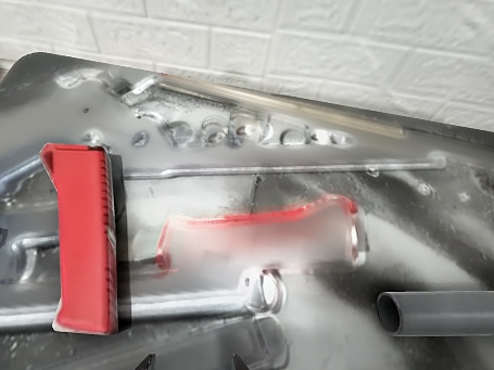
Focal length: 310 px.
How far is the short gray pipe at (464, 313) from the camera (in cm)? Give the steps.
Real size ≈ 2.2 cm
Edge pixels: (464, 291), (464, 335)
Size in the image = 335 - 291 = 44 px
Distance from the camera = focal length × real size / size in the image = 310 × 2.2 / 44 = 15.5 cm
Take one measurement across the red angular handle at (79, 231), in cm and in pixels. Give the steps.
Real size ≈ 11.3 cm
Edge pixels: (74, 144), (86, 334)
Size in the image = √((86 - 74)² + (334 - 144)²) = 190 px
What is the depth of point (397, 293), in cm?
16.2
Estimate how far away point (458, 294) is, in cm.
16.1
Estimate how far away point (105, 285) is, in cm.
16.1
